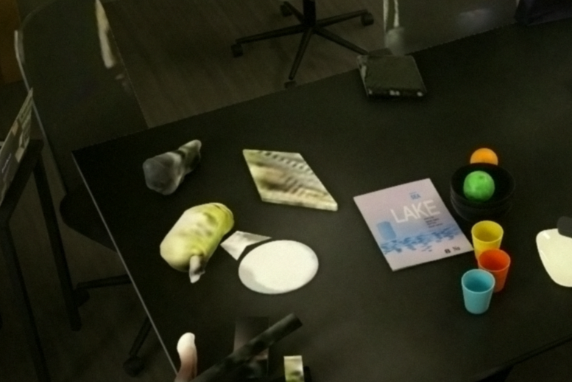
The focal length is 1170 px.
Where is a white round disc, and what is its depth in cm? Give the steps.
Pixel: (296, 266)
Endpoints: (239, 267), (317, 267)
Size in the image = 317 - 239 = 78 px
Physical size ≈ 19.0 cm
Distance = focal length · physical size / size in the image = 1170 · 19.0 / 78 = 285.0 cm
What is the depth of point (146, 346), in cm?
359.7
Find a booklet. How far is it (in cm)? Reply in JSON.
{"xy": [403, 233], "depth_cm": 295.1}
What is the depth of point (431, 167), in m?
3.181
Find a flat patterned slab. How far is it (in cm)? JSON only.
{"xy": [302, 184], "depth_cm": 308.3}
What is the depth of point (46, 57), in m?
3.334
